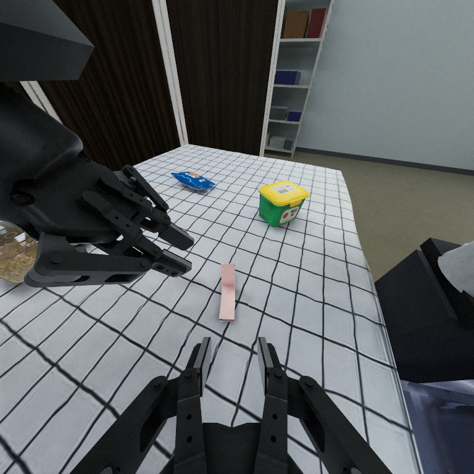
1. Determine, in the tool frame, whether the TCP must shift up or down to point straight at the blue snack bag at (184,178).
up
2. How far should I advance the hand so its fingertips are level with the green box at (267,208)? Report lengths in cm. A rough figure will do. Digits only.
18
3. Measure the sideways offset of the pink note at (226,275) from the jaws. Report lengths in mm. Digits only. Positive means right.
-12
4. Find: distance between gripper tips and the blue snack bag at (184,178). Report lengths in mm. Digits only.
416
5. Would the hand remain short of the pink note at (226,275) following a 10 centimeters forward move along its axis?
nope
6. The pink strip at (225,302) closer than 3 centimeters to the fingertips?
nope
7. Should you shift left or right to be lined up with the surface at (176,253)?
left
